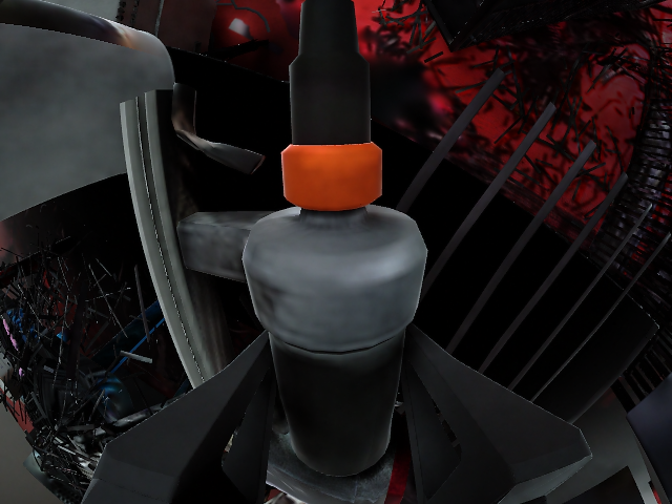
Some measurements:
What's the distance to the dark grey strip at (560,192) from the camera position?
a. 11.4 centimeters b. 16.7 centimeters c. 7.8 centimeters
b. 16.7 centimeters
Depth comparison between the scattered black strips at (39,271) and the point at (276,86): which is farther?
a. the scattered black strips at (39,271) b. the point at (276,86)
a. the scattered black strips at (39,271)
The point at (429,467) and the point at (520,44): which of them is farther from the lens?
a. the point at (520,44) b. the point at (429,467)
a. the point at (520,44)
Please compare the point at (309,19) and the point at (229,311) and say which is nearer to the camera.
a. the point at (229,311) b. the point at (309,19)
b. the point at (309,19)
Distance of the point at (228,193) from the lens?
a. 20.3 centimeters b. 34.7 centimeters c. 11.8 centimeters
a. 20.3 centimeters
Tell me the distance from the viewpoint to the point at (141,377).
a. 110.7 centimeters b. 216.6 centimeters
a. 110.7 centimeters
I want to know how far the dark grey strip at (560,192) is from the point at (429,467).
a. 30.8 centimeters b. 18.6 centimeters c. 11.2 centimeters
b. 18.6 centimeters
